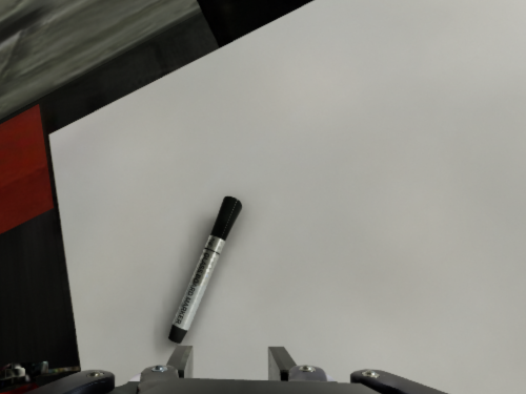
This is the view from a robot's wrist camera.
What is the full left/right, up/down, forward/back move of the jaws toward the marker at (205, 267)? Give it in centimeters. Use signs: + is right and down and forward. [-1.9, -4.5, 14.2]
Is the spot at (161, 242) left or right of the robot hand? left
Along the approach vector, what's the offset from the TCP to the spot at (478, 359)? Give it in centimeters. 8.9
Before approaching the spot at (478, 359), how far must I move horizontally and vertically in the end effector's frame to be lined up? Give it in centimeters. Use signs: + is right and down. [17.6, 1.9]
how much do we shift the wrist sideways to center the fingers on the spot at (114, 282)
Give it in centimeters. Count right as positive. -11.3
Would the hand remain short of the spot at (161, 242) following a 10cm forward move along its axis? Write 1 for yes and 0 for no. 1
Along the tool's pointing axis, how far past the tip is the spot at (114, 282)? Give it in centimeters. 18.4
